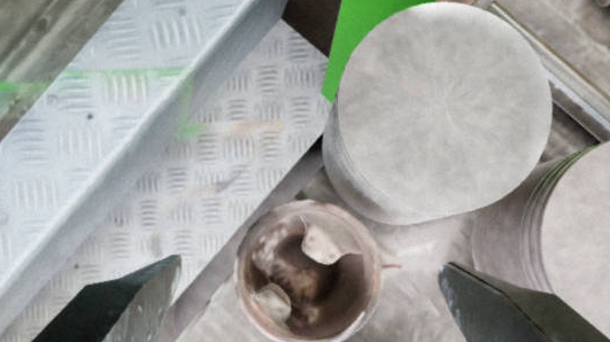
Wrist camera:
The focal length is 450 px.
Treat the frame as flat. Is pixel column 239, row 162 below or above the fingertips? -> In the frame, pixel column 239, row 162 is above the fingertips.
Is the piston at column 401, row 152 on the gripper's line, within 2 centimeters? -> Nope.
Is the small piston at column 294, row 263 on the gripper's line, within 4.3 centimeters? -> Yep.
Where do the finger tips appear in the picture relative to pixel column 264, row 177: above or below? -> In the picture, the finger tips are below pixel column 264, row 177.
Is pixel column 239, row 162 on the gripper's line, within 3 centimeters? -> Nope.
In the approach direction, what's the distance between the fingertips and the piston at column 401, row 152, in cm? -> Still 3.5 centimeters.
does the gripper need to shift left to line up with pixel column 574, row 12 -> Nope.
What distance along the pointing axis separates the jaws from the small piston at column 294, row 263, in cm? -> Roughly 7.2 centimeters ahead of the tips.
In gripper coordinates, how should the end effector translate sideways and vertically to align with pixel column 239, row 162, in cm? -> You'd move 6.3 centimeters left and 3.9 centimeters down.
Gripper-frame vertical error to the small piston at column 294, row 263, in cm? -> Go 3.1 centimeters down.
